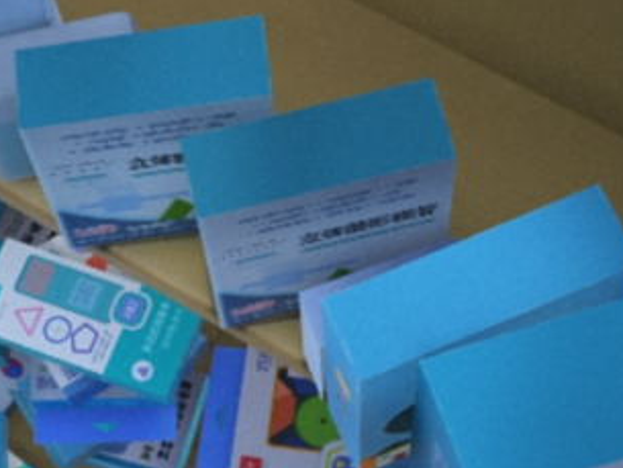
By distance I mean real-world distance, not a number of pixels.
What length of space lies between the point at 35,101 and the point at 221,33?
0.395 ft

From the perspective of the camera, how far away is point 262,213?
1.010m

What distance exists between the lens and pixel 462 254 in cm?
96.0

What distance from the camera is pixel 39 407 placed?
4.457 ft

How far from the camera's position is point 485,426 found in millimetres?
911

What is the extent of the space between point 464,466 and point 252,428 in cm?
40.0

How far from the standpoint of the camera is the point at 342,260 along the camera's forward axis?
1.109m

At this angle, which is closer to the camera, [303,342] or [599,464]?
[599,464]

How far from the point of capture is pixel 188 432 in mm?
1437

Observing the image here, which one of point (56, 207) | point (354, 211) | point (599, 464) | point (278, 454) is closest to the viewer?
point (599, 464)

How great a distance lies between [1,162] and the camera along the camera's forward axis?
118.0 centimetres

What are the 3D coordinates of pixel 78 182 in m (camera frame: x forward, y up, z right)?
(1.099, 0.033, -0.151)

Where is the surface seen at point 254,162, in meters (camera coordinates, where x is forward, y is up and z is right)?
(1.007, 0.042, -0.034)

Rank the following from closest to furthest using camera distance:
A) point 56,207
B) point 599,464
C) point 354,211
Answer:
point 599,464 → point 354,211 → point 56,207

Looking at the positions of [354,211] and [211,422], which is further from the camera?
[211,422]

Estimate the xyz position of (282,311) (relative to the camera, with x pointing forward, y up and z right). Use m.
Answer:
(1.168, -0.053, -0.020)

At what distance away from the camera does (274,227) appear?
103.3cm

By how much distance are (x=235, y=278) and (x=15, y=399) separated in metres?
0.404

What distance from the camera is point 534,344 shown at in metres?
0.928

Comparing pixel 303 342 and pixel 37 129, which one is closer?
pixel 37 129

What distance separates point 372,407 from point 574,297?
0.431 ft

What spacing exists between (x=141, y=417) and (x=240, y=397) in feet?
0.302

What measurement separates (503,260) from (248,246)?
172 millimetres
